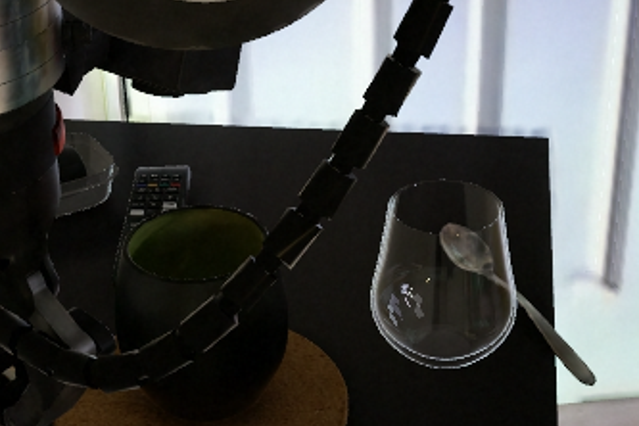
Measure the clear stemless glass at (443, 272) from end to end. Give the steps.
Real size ≈ 11.9 cm
Endpoints: (443, 178), (443, 367)
Size in pixels = 367 - 178 = 189 px
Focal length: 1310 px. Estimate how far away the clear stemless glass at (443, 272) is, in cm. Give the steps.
Depth = focal length · real size / size in pixels = 1310 · 11.9 / 189 = 82.5 cm
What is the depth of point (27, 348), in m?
0.39
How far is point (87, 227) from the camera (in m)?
1.03
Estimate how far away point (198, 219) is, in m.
0.82
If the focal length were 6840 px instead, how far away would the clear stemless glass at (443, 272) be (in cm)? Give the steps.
Depth = focal length · real size / size in pixels = 6840 · 11.9 / 189 = 430.7 cm
